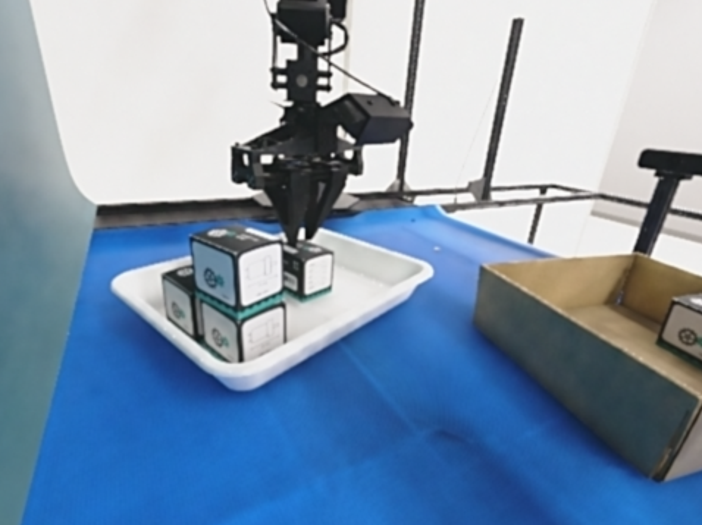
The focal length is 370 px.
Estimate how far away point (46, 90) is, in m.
0.591
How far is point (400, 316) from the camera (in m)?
0.422
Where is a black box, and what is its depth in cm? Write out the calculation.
Location: (253, 283)
Edge pixels: (194, 273), (283, 270)
Span in the image = √((283 − 194)² + (273 − 270)²) = 89 px
True span ≈ 7.2 cm
Distance = focal length × true span / span in the image = 370 × 7.2 / 89 = 29.9 cm
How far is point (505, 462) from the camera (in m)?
0.249
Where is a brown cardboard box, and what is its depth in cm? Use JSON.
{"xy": [566, 299], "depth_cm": 44.8}
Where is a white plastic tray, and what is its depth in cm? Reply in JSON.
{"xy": [359, 277], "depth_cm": 50.4}
